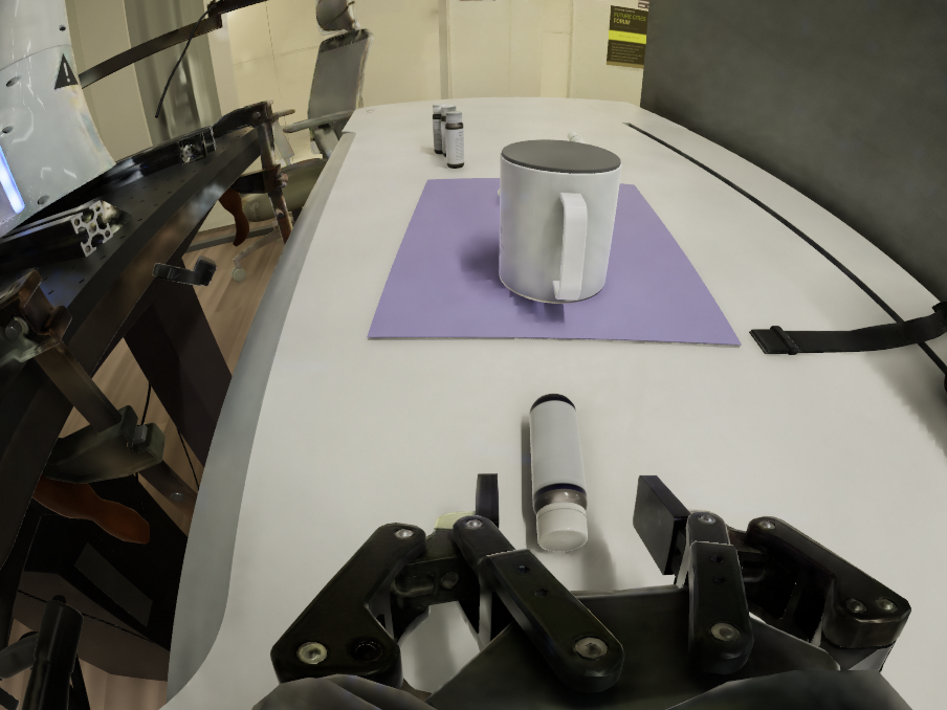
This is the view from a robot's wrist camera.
If the gripper were to line up with the spot at (118, 452), would it shift left or right?
Looks like left.
If the gripper were to line up with the purple sheet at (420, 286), would it shift left or right?
Looks like left.
If the gripper were to line up with the white mug at (577, 180), would it shift left or right?
Looks like right.
If the gripper were to line up with the spot at (48, 287), would it shift left or right?
Looks like left.
If the gripper were to line up with the spot at (365, 398), would it shift left or right?
Looks like left.
